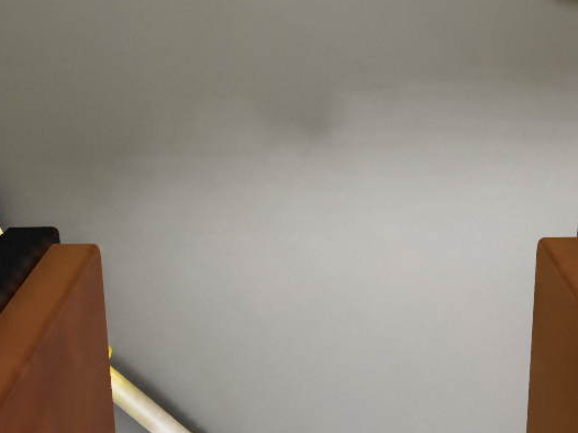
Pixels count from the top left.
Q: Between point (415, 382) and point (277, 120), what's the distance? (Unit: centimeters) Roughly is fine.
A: Straight line: 5cm.
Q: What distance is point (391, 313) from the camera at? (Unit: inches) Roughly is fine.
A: 6in from the camera.
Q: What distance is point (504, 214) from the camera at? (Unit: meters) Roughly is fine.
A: I'd say 0.16m.
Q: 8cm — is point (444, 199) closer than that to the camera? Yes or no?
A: no
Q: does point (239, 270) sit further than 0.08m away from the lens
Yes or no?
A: yes
